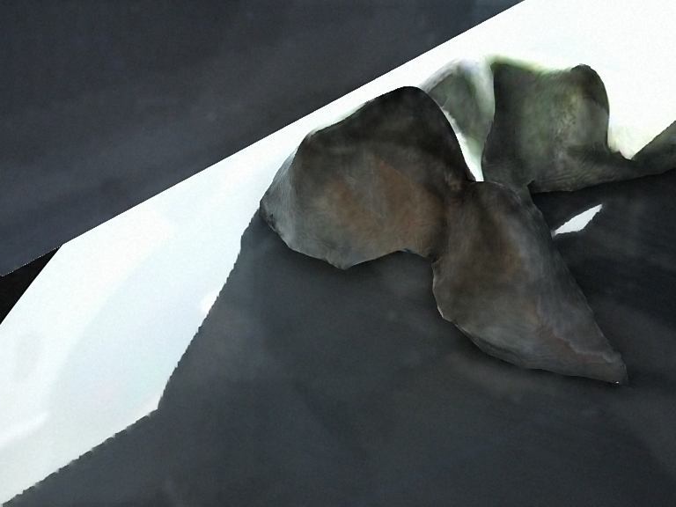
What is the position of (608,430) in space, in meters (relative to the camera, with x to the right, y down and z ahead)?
(0.080, 0.053, 0.155)

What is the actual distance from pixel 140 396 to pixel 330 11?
0.467 ft

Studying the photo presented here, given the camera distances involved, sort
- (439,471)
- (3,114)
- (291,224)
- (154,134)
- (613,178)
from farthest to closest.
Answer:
(613,178) → (291,224) → (439,471) → (154,134) → (3,114)

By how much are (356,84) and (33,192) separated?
100mm

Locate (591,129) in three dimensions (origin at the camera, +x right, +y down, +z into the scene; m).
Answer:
(0.092, -0.045, 0.190)

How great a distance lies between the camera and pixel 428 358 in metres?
0.173

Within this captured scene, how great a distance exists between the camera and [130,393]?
176 millimetres

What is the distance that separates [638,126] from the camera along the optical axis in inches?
8.28

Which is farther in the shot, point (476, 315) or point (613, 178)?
point (613, 178)

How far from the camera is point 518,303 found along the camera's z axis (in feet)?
0.496

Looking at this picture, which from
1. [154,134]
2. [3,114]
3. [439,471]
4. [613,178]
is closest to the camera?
[3,114]

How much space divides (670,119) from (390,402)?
0.164 meters

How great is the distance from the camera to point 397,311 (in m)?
0.185

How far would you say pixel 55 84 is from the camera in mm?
108

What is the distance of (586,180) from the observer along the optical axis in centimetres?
20.7

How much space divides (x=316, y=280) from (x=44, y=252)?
0.321ft

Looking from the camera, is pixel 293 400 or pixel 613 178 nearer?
pixel 293 400

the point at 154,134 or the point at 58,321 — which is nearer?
the point at 154,134

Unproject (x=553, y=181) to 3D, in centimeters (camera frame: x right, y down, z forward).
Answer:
(8.6, -2.9, 20.7)

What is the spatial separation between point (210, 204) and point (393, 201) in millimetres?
94

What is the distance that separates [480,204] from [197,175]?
0.459ft

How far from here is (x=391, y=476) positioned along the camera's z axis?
5.98 inches

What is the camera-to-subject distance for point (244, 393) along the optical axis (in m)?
0.171
